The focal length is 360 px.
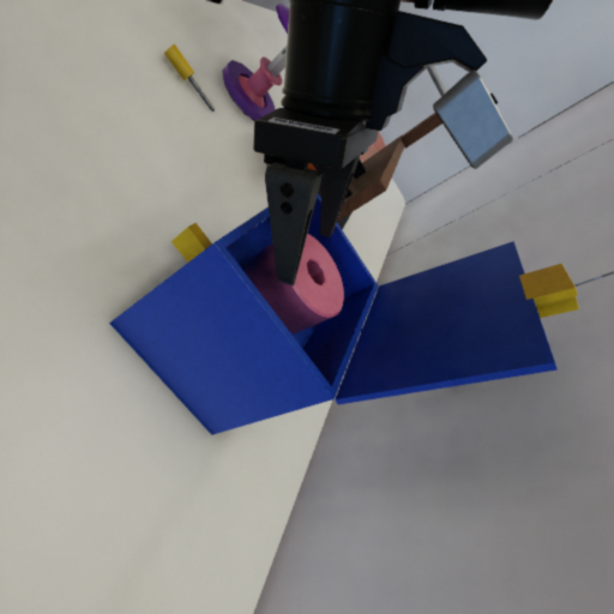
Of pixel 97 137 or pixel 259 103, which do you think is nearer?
pixel 97 137

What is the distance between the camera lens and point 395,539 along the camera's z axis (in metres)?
0.27

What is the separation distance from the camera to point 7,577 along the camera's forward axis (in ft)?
0.62

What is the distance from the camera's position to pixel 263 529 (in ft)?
1.03

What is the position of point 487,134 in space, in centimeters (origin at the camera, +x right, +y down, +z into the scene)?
(9.2, -8.8, 18.5)

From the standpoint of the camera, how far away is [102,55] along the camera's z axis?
1.248ft

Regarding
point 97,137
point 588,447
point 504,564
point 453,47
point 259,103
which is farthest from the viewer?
point 259,103

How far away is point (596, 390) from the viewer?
10.57 inches

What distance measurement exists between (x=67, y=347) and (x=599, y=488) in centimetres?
35.2

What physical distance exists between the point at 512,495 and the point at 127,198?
1.286ft

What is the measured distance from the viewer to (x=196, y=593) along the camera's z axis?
254 millimetres

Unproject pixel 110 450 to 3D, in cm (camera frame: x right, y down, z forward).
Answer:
(-13.3, 9.7, 24.7)

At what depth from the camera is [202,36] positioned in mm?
557

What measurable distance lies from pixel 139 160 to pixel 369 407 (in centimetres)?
36.0

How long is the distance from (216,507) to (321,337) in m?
0.16

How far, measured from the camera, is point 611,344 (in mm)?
291

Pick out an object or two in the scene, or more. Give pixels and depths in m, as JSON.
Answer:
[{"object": "pink flanged spool", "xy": [259, 88], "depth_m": 0.561}, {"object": "chest", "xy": [410, 344], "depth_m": 0.248}, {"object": "purple disc", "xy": [232, 70], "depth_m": 0.550}]

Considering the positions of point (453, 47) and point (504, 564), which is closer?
point (453, 47)
